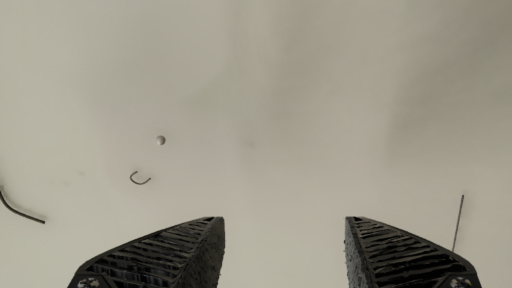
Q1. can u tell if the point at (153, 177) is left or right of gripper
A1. Left.

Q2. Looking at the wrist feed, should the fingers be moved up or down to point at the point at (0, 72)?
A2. Up.

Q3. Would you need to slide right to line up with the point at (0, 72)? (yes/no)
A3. No.

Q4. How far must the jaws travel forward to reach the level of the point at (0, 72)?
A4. 3.4 centimeters.

